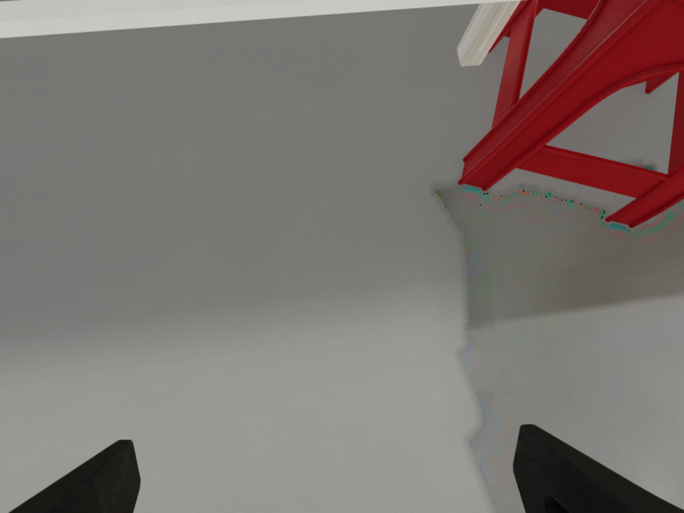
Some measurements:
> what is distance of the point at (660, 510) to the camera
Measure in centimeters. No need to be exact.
~7 cm
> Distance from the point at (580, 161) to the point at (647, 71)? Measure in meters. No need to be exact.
~0.19 m
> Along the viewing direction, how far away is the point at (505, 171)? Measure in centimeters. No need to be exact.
~73 cm
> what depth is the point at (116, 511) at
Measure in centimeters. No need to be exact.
~9 cm
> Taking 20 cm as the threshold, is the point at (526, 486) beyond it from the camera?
No
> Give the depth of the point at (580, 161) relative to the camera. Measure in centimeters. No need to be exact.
~66 cm
